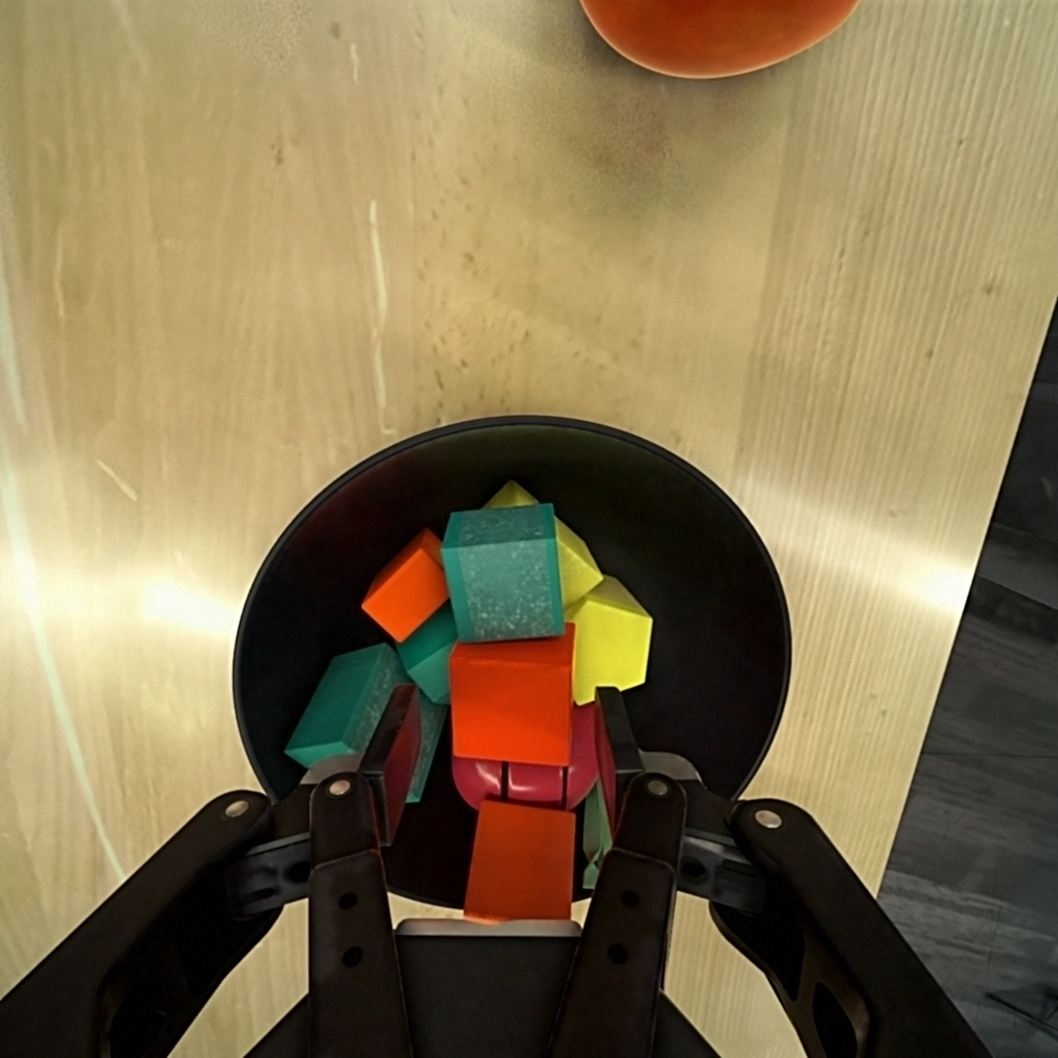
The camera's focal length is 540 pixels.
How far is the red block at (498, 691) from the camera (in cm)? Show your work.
Real size ≈ 3.6 cm
Opposite edges: (450, 690), (573, 694)
Size in the image = sqrt((573 - 450)^2 + (694 - 690)^2) = 123 px
Distance from the camera = focal length * real size / size in the image = 540 * 3.6 / 123 = 15.8 cm
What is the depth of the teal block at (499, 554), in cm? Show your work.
Real size ≈ 4.0 cm
Opposite edges: (495, 508), (507, 639)
Size in the image = sqrt((507 - 495)^2 + (639 - 508)^2) = 132 px
Distance from the camera = focal length * real size / size in the image = 540 * 4.0 / 132 = 16.4 cm
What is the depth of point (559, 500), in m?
0.209
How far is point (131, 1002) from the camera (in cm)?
9.0
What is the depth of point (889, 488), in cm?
22.9
